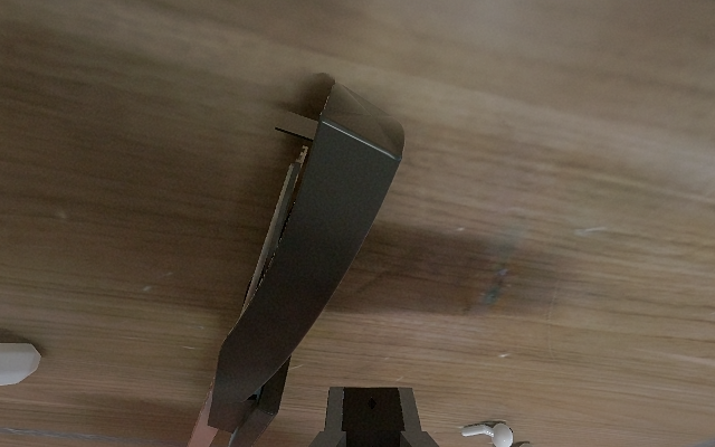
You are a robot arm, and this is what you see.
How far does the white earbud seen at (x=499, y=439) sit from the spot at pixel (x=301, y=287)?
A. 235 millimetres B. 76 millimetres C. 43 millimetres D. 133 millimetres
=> A
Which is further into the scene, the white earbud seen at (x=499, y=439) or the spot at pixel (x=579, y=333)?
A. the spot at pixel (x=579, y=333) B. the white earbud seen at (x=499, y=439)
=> B
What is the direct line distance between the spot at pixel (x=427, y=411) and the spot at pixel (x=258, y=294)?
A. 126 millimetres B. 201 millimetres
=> B
